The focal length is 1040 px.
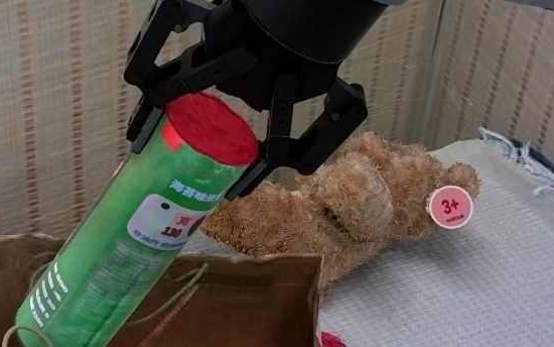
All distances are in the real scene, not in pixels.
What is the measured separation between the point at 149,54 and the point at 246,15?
0.193 feet

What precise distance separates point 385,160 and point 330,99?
0.599 m

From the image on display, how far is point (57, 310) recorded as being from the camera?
0.670m

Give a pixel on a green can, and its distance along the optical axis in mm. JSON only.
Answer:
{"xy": [136, 256], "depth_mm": 638}

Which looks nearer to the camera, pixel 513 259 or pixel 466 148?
pixel 513 259

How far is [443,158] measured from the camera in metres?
1.421

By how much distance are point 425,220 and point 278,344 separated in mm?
402

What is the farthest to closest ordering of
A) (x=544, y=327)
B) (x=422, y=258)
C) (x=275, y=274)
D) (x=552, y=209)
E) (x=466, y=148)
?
(x=466, y=148) > (x=552, y=209) > (x=422, y=258) > (x=544, y=327) > (x=275, y=274)

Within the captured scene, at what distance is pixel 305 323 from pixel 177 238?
21.9cm

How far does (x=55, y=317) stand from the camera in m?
0.673

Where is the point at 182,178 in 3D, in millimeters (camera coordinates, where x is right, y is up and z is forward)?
(-55, -3, 605)

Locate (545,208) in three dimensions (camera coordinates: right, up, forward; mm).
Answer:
(344, -45, 1351)

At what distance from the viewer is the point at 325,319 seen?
1.145 meters

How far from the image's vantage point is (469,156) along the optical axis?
4.694 ft

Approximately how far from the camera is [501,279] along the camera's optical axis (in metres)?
1.227

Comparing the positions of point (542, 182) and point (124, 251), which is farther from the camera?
point (542, 182)

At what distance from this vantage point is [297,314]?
81.9 centimetres

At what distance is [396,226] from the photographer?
119.8 centimetres
